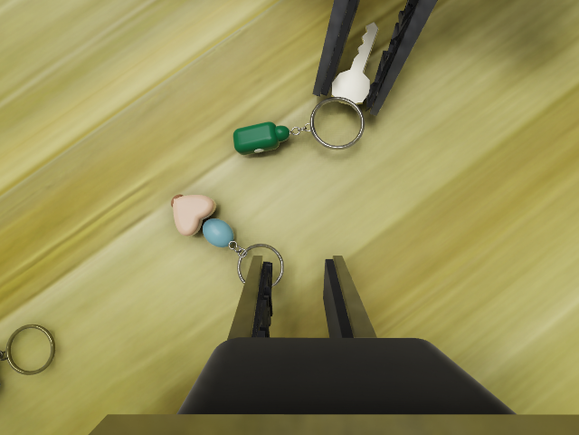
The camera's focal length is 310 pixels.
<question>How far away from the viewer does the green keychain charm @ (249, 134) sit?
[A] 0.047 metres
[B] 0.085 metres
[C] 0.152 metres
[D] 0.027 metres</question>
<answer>[C] 0.152 metres</answer>
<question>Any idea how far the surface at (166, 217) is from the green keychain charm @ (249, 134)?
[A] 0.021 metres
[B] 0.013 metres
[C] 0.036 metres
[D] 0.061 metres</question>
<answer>[D] 0.061 metres</answer>
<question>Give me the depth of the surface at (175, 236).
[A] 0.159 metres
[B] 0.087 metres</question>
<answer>[A] 0.159 metres</answer>
